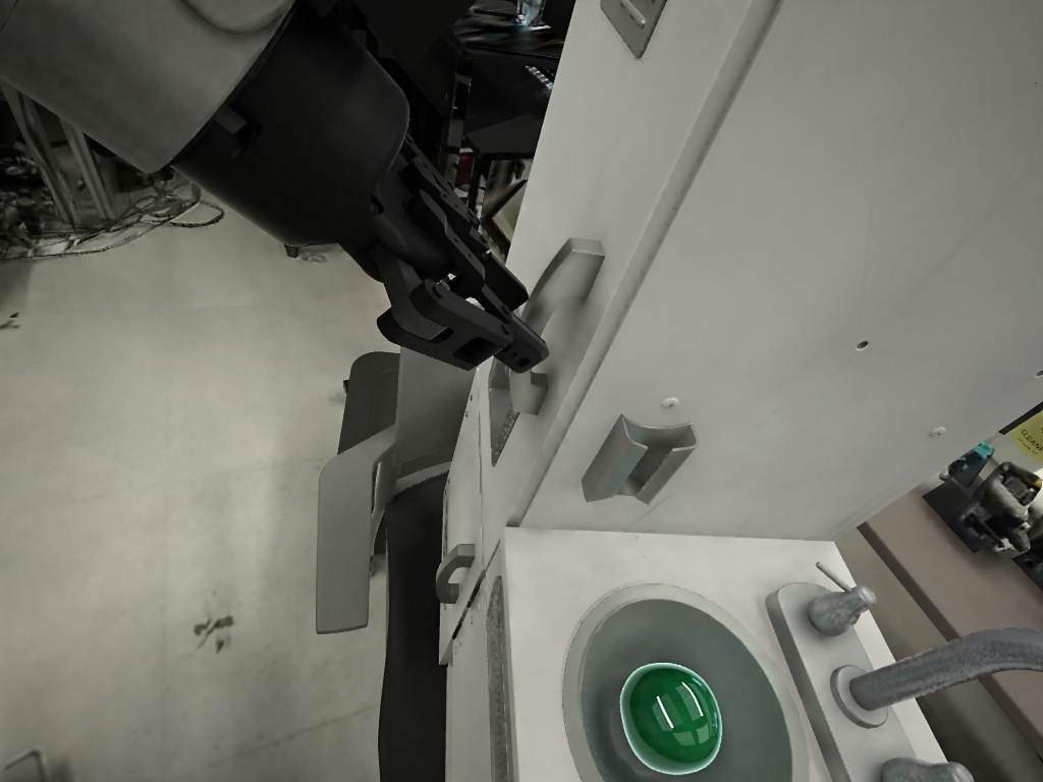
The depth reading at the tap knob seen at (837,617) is 358 mm.
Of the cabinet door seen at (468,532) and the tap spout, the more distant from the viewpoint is the cabinet door.
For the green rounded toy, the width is 65 mm.
